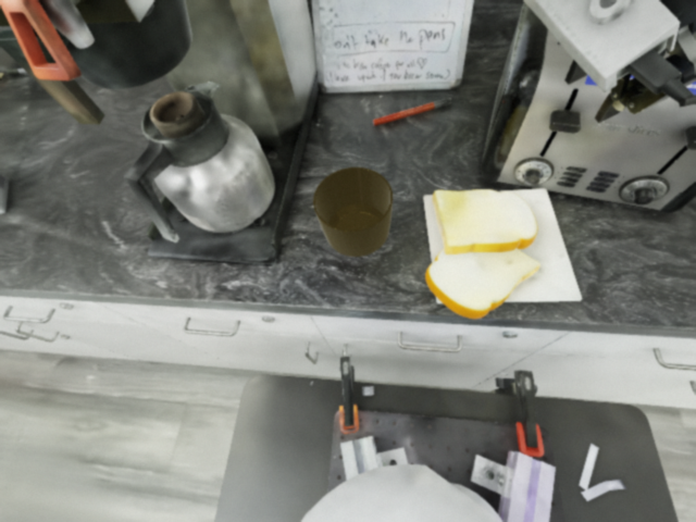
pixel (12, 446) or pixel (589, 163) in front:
pixel (589, 163)
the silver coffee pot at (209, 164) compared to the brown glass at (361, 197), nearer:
the silver coffee pot
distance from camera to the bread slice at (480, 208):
481 mm
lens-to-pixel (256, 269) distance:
521 mm
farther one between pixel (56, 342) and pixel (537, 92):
pixel (56, 342)
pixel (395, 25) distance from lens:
606 mm
